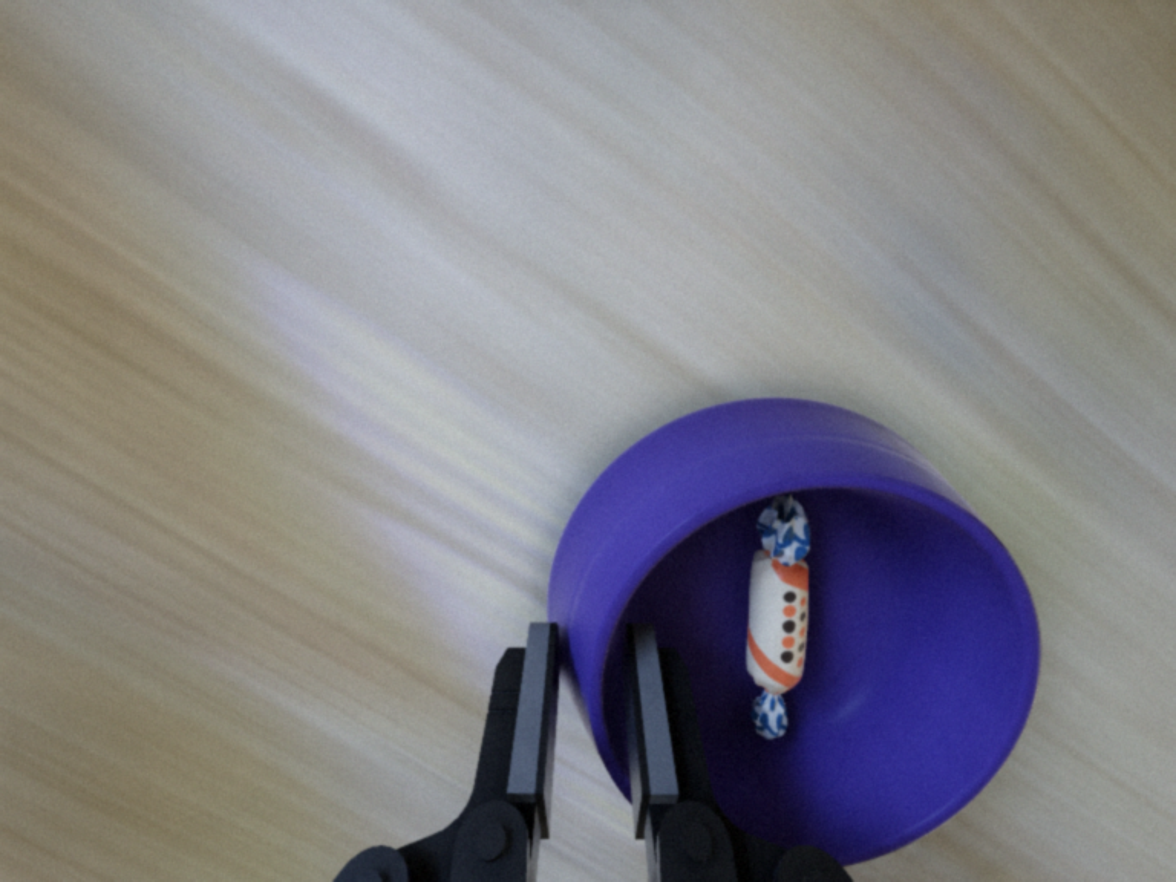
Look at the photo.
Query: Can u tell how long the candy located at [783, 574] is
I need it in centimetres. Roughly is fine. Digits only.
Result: 7
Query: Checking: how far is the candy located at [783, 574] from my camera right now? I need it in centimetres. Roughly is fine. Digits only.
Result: 12
